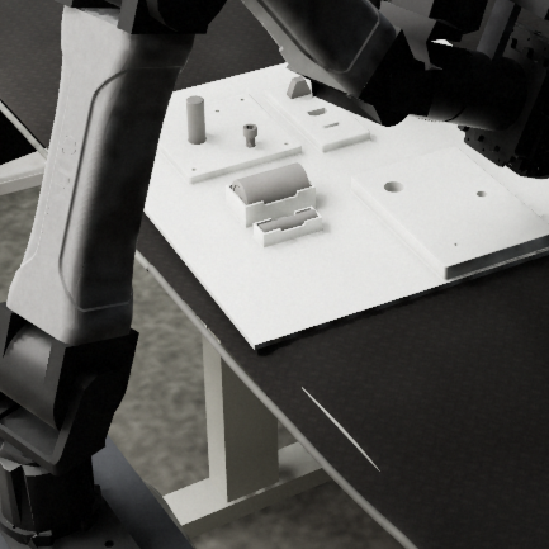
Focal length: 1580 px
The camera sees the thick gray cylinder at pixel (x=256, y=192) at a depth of 4.3 ft.
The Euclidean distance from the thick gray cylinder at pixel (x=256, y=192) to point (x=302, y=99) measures 0.6 ft.
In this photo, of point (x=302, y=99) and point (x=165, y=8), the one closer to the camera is point (x=165, y=8).
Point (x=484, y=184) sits 4.4 ft from the camera.
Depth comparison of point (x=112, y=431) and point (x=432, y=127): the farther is point (x=112, y=431).
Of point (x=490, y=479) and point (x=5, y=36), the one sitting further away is point (x=5, y=36).
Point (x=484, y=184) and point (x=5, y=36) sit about 1.8 ft from each other.
